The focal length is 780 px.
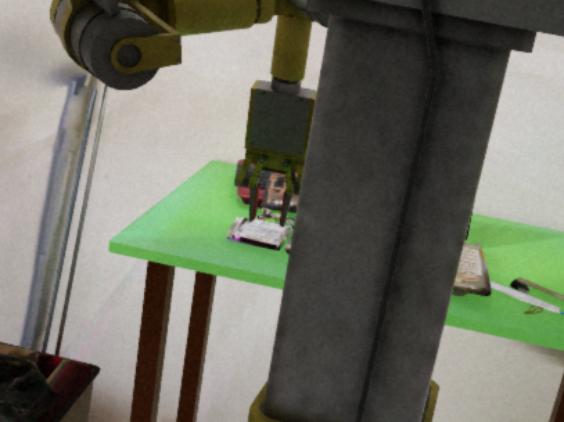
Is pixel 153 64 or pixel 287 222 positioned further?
pixel 287 222

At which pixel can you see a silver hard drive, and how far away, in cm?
(265,235), 115.9 cm

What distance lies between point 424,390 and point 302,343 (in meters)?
0.098

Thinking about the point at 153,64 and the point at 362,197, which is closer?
the point at 362,197

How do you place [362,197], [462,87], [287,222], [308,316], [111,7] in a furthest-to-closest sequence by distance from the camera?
[287,222] > [111,7] > [308,316] > [362,197] > [462,87]

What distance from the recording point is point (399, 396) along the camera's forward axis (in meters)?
0.580

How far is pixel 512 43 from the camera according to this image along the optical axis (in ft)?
1.574

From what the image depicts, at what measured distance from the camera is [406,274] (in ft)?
1.816

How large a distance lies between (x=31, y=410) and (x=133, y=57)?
98.9 cm

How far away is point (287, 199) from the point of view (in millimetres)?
1167

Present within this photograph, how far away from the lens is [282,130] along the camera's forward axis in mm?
1109

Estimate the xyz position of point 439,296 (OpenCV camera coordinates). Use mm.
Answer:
(113, 61, 552)

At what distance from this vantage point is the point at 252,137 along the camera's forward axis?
1122 mm

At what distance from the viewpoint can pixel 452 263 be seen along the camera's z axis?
546 millimetres

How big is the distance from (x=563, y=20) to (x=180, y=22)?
529 millimetres

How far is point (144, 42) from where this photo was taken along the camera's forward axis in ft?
2.537

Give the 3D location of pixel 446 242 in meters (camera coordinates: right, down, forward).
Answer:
(0.115, 0.022, 0.539)

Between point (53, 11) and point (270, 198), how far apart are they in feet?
1.752
